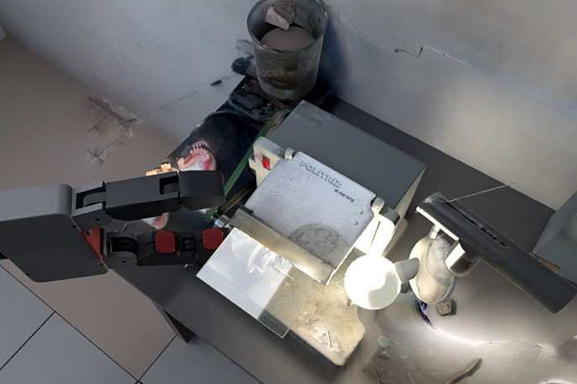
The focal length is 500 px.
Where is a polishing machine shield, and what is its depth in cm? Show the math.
Location: (288, 238)
Endpoints: (238, 306), (336, 171)
Size in the image = √((336 − 238)² + (306 − 171)²) = 167 px
Real size ≈ 24.1 cm
Depth = focal length × real size / size in the image = 500 × 24.1 / 167 = 72.2 cm
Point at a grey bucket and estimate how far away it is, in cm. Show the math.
Location: (274, 47)
Endpoints: (253, 50), (321, 50)
Size in the image = 321 − 253 = 68 px
Real size ≈ 13.7 cm
Depth = focal length × real size / size in the image = 500 × 13.7 / 68 = 100.7 cm
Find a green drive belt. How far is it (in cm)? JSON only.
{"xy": [267, 127], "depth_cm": 88.8}
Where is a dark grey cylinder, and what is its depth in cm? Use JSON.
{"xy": [508, 255], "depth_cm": 64.7}
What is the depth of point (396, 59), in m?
0.998
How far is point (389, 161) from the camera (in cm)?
79.1
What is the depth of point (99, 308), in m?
1.748
